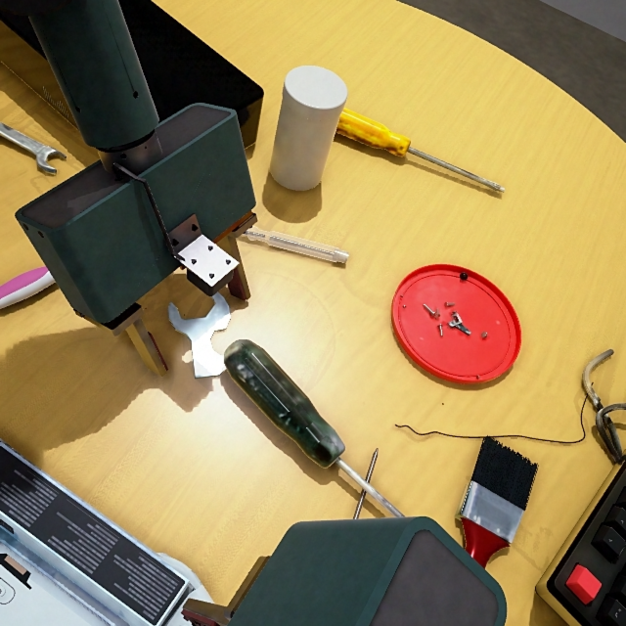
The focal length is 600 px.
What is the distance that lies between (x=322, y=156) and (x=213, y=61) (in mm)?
139

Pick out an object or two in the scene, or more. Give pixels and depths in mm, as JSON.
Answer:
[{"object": "paint brush", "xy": [505, 477], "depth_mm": 461}, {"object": "red round lid", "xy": [467, 357], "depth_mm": 522}, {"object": "clear handled tester screwdriver", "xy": [314, 245], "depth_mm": 539}, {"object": "silver wrench", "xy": [201, 327], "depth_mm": 486}, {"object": "green handled screwdriver", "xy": [309, 434], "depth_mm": 432}]

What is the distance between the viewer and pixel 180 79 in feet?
1.786

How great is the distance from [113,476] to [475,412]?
28.7 cm

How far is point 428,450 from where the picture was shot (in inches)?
18.59

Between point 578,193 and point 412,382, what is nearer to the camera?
point 412,382

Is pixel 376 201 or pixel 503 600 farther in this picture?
pixel 376 201

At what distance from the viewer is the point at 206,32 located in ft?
2.251

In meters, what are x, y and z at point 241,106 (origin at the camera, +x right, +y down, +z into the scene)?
(-0.065, -0.188, 0.544)

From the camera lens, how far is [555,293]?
0.585 m

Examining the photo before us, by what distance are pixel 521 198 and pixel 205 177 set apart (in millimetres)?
387

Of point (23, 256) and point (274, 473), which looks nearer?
point (274, 473)

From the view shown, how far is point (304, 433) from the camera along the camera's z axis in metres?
0.433

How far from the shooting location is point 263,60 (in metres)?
0.681

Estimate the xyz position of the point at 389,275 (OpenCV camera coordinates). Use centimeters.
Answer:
(7.1, -3.5, 55.6)

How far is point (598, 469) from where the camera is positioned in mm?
494

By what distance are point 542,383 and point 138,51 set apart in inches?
18.62

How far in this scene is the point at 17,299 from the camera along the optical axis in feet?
1.504
